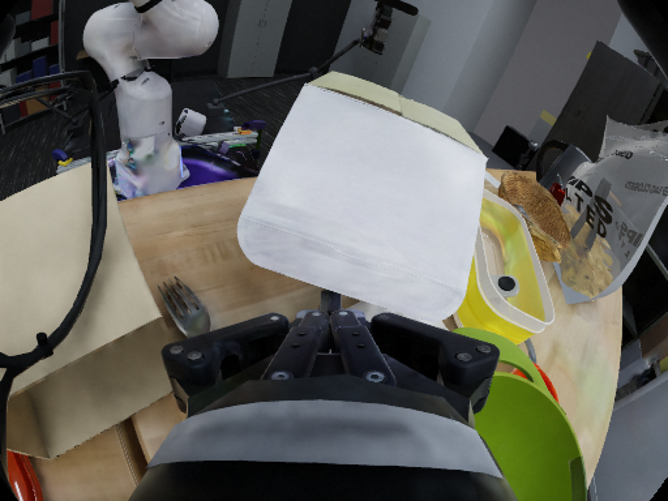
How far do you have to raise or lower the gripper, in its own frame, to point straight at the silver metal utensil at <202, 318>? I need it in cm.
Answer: 1.8 cm down.
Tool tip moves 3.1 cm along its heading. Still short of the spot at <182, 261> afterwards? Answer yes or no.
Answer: Yes.
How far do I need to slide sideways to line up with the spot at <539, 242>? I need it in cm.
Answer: 32.6 cm to the right.
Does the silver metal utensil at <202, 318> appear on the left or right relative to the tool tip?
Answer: Left.
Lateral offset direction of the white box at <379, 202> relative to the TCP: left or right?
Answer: Right.
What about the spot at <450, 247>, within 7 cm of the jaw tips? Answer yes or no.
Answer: No.
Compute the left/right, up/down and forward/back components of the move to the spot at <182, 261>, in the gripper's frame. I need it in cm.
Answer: 14.0 cm to the left / 1.4 cm up / 6.3 cm forward.
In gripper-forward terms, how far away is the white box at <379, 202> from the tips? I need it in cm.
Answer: Approx. 1.1 cm.
